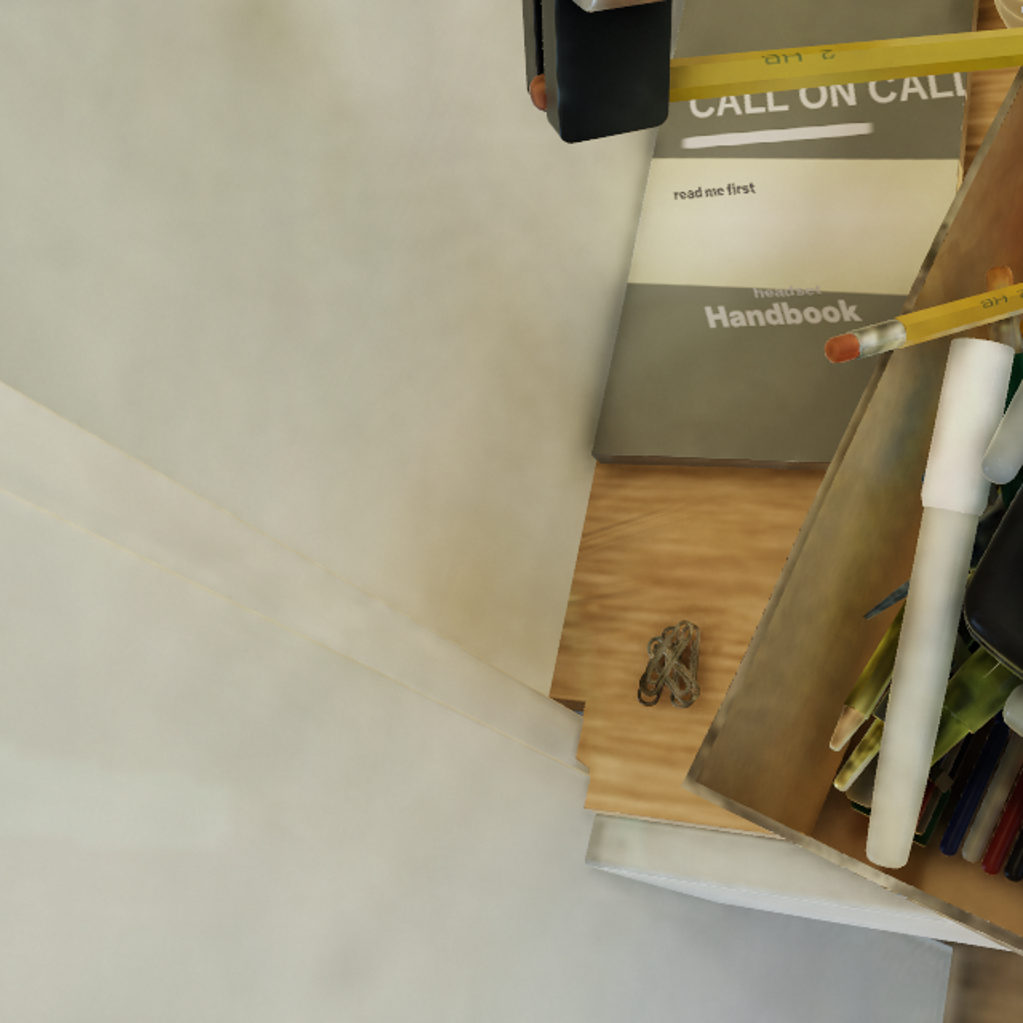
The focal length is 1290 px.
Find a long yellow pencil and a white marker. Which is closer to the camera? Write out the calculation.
Long yellow pencil: pixel (871, 67), depth ~ 25.8 cm
White marker: pixel (926, 636), depth ~ 32.3 cm
Depths: 25.8 < 32.3
Answer: long yellow pencil
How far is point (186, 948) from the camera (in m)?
0.265
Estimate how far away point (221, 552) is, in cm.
27.6
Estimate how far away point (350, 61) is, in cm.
33.9
